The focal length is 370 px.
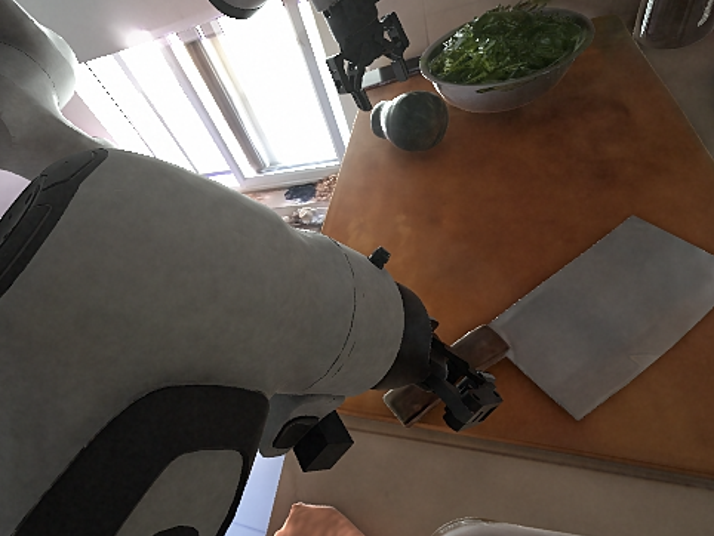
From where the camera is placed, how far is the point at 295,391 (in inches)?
7.23

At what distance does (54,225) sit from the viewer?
0.089 meters

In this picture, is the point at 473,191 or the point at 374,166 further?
the point at 374,166

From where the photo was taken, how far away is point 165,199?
0.361 feet

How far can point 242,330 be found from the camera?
0.132 m

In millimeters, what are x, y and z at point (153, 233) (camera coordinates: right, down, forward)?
(-63, -11, 105)

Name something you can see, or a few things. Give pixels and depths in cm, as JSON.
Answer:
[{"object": "large round bowl", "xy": [455, 96], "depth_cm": 60.5}, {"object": "dark green squash", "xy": [393, 120], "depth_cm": 57.3}, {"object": "steel cleaver", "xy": [622, 295], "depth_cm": 39.8}, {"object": "chopped green vegetables", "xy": [505, 43], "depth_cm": 56.5}]

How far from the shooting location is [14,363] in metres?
0.095

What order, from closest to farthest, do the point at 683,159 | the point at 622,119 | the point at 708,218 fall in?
the point at 708,218, the point at 683,159, the point at 622,119

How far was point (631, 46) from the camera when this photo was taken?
0.647 metres

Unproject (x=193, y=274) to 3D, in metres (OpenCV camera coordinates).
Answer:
(-0.053, 0.002, 0.114)

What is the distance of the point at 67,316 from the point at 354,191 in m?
0.534

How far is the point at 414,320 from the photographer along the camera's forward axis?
23.6cm

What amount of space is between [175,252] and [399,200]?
0.481 metres

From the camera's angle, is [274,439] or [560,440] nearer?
[274,439]

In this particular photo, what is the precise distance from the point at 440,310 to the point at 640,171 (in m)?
0.300

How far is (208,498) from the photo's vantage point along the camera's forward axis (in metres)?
0.138

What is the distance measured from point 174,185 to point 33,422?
0.086 meters
